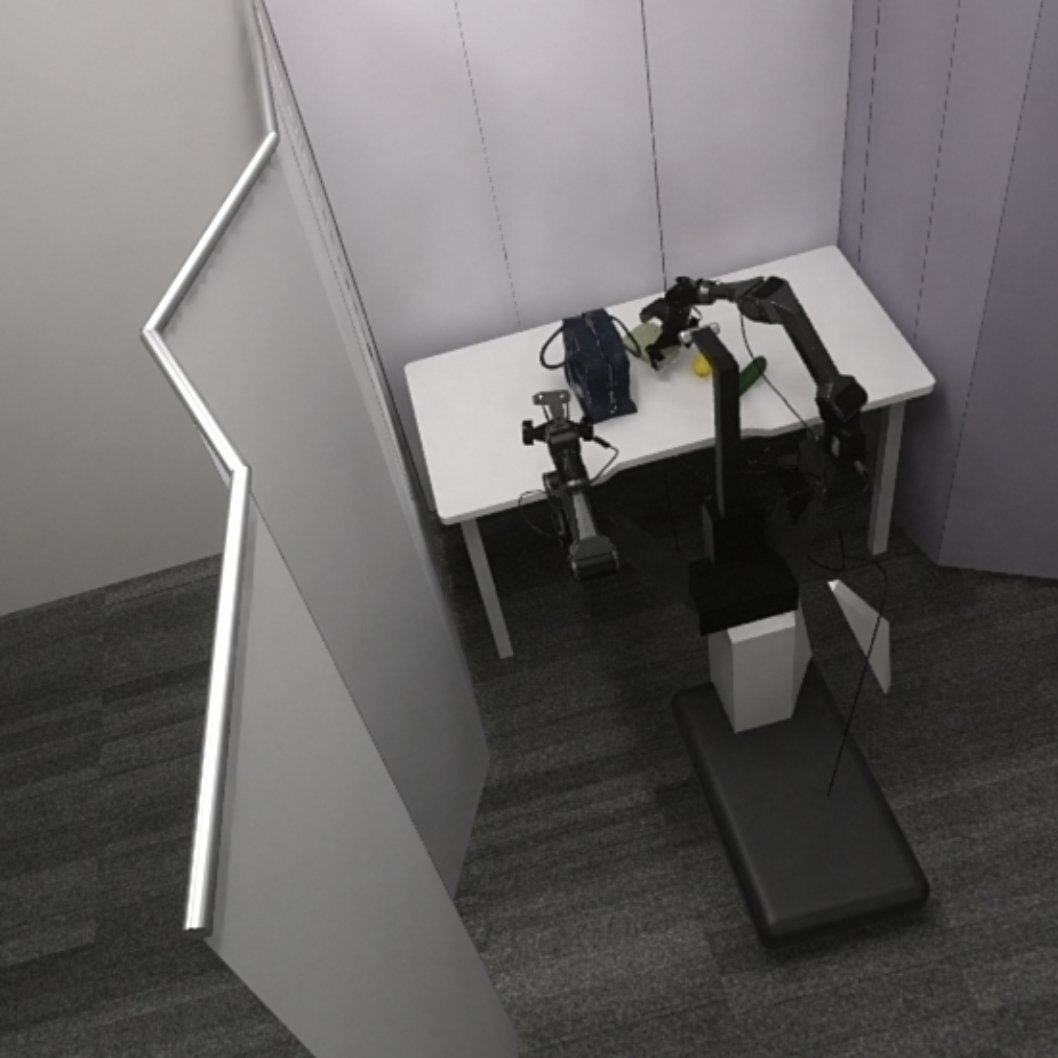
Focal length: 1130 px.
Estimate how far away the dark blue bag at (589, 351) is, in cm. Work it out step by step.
Real size: about 27.0 cm
Edges: (562, 321), (635, 404)
Apparent size = sqrt((635 - 562)^2 + (404 - 321)^2) = 111 px
Depth = focal length * real size / apparent size = 1130 * 27.0 / 111 = 274.9 cm
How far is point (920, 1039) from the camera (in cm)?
238.2
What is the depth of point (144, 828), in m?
3.116
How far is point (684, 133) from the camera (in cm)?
272.2
